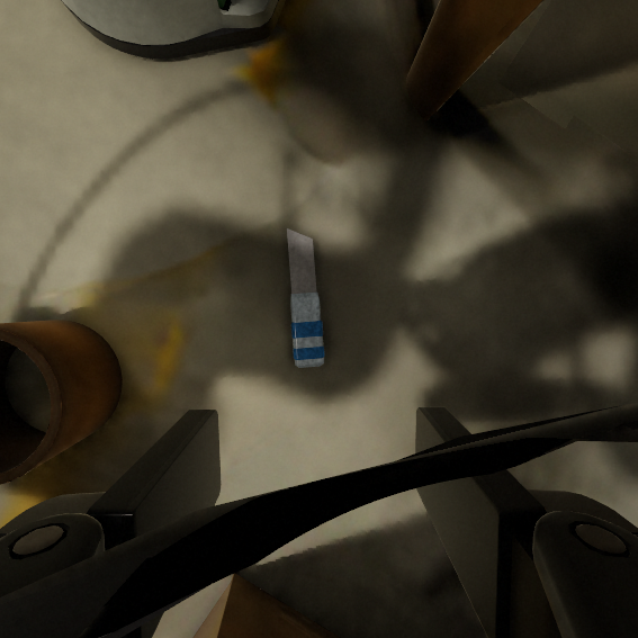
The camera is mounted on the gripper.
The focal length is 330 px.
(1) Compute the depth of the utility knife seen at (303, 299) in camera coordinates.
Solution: ~235 mm.
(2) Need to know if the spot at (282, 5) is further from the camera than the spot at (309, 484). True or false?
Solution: True.
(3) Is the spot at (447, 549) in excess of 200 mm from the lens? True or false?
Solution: False.
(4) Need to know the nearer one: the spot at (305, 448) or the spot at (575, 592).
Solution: The spot at (575, 592).
